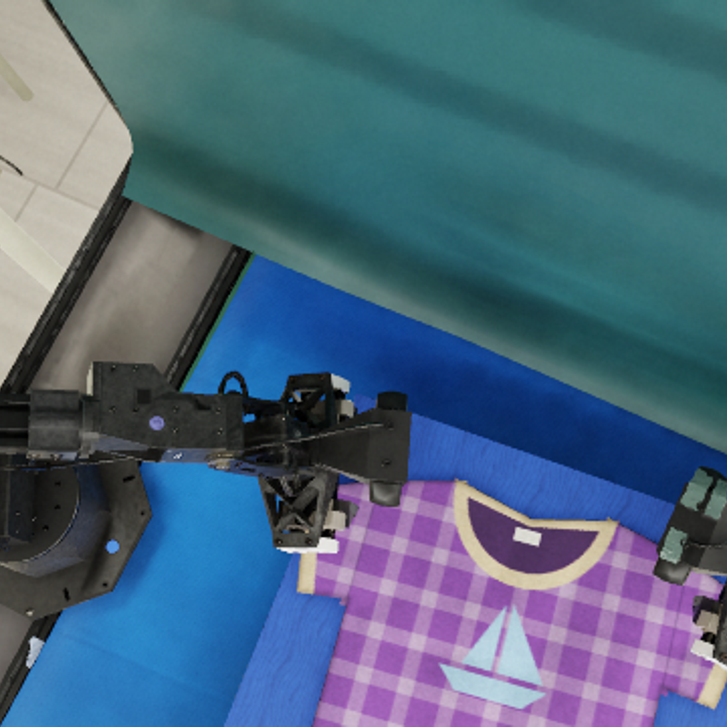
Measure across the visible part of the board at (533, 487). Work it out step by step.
Physical size ≈ 5.7 cm
Opposite edges: (524, 514), (544, 458)
Apparent size = sqrt((544 - 524)^2 + (514 - 458)^2) = 59 px
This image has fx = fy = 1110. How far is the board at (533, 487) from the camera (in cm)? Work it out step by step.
Distance = focal length * physical size / apparent size = 1110 * 5.7 / 59 = 107.2 cm
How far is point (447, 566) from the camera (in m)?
1.029
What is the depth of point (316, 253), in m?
1.208
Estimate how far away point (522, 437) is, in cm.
116.0
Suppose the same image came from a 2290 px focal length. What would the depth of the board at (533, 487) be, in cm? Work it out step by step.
Distance = focal length * physical size / apparent size = 2290 * 5.7 / 59 = 221.2 cm
